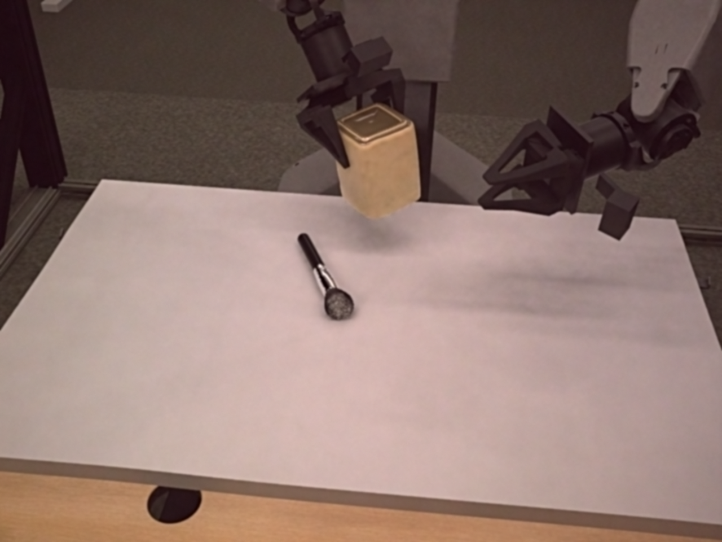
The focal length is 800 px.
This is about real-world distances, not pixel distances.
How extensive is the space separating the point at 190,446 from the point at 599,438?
397 mm

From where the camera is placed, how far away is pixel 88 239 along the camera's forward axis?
103.6cm

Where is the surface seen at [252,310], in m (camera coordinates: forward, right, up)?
(0.928, -0.126, -0.046)

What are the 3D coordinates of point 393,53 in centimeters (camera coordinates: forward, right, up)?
(115.7, 4.7, 31.3)

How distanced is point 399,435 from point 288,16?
523mm

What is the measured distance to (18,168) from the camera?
2.385m

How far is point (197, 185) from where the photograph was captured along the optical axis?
2326mm

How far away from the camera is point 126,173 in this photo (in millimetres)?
2375

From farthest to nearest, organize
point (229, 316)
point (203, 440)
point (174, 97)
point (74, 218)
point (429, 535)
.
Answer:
point (174, 97), point (74, 218), point (229, 316), point (203, 440), point (429, 535)

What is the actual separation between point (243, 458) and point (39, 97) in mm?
1637

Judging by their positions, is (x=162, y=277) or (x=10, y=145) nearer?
(x=162, y=277)

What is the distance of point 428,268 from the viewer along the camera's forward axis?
3.276 feet

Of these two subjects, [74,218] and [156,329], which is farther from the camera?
[74,218]

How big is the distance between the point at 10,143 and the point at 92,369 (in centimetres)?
136.3

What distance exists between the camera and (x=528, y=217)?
109.4 cm

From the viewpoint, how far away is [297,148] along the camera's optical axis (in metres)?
2.513

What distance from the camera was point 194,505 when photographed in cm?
140.5
